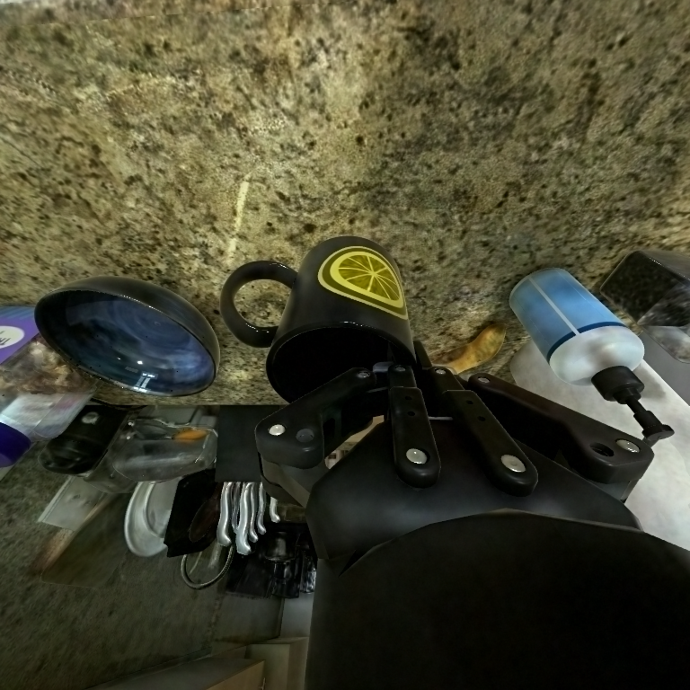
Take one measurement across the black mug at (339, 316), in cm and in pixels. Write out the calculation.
True span ≈ 9.7 cm
Edges: (234, 336), (406, 304)
Span in pixels = √((406 - 234)² + (336 - 304)²) = 175 px
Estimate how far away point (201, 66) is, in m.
0.198
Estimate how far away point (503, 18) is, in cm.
17.8
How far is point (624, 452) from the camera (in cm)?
8.1
